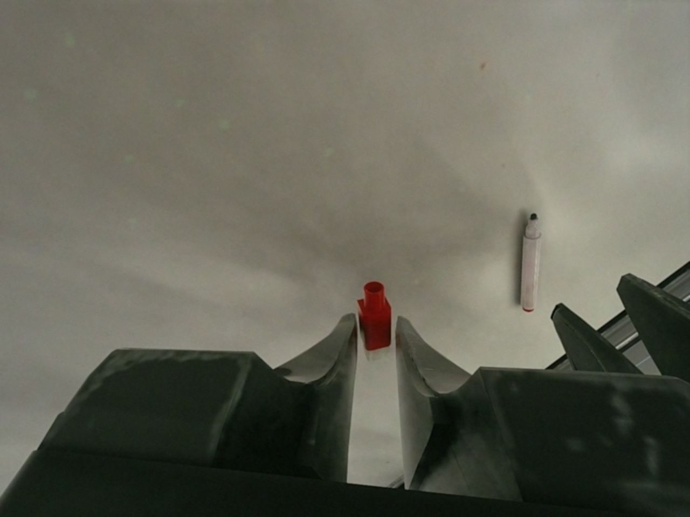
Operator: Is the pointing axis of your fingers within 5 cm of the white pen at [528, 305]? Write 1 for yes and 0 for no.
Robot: 0
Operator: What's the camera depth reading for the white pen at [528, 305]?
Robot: 21.8 cm
